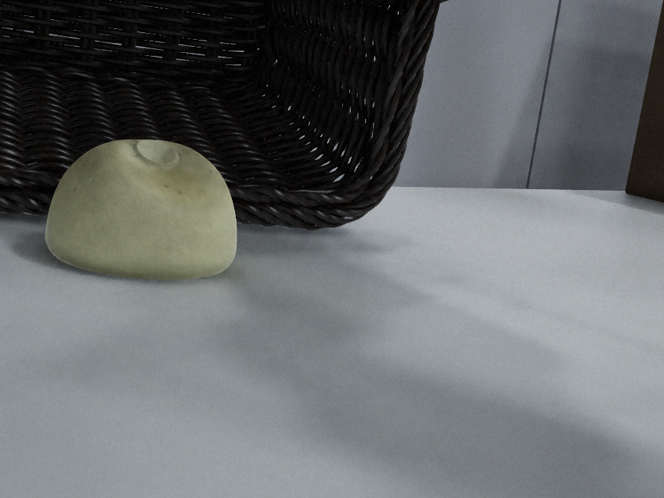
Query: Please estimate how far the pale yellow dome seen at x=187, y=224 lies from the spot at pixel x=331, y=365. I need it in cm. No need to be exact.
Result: around 8 cm
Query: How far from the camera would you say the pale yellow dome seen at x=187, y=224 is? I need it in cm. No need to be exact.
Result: around 30 cm
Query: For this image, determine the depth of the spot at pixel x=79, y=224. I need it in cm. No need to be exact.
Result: around 30 cm
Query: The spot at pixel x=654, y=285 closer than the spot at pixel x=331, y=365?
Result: no
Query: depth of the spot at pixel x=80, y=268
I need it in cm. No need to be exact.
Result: around 30 cm
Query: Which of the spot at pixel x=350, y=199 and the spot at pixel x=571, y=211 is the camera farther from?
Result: the spot at pixel x=571, y=211
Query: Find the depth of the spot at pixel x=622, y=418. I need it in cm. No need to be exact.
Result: around 23 cm
